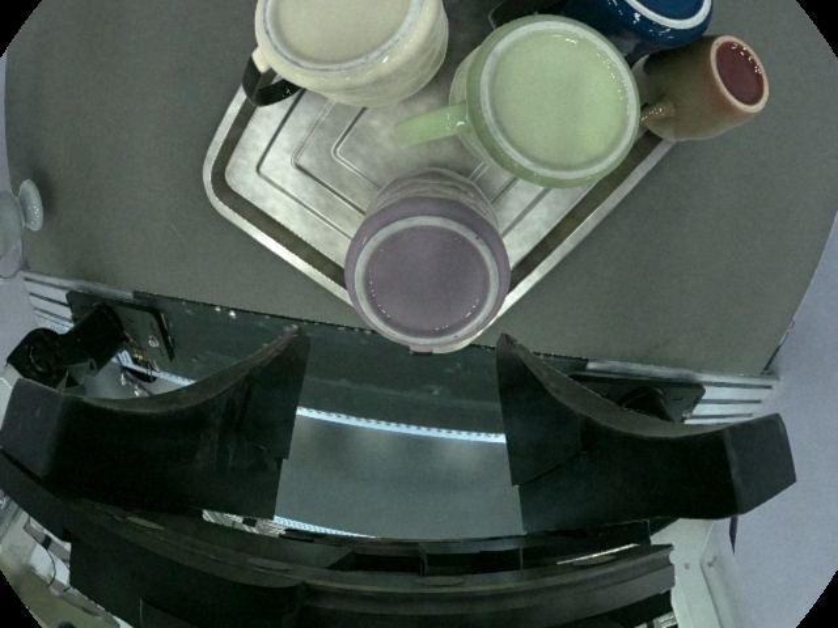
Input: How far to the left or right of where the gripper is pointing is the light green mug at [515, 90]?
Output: 45 mm right, more or less.
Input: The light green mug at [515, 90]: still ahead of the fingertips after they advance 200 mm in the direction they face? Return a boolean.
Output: False
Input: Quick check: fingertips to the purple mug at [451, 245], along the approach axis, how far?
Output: 38 mm in the pointing direction.
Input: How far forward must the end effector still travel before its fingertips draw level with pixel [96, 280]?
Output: Pixel [96, 280]: 110 mm.
